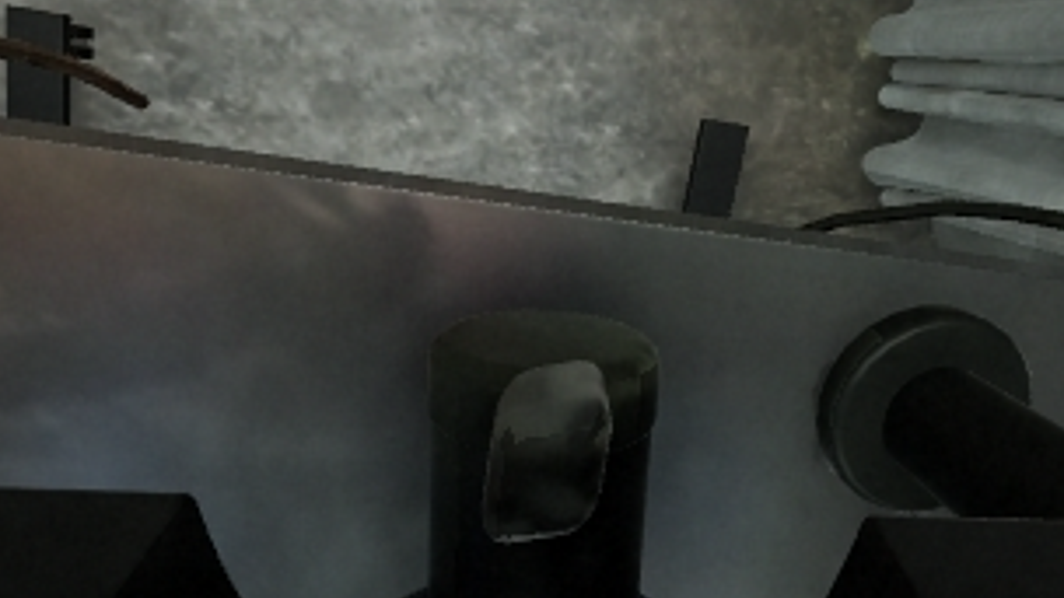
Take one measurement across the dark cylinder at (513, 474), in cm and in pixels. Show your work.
True size ≈ 3.6 cm
Endpoints: (430, 472), (647, 478)
Size in the image = √((647 - 430)² + (478 - 472)²) = 217 px
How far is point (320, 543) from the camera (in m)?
0.169
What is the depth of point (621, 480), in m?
0.116
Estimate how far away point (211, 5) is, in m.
1.023
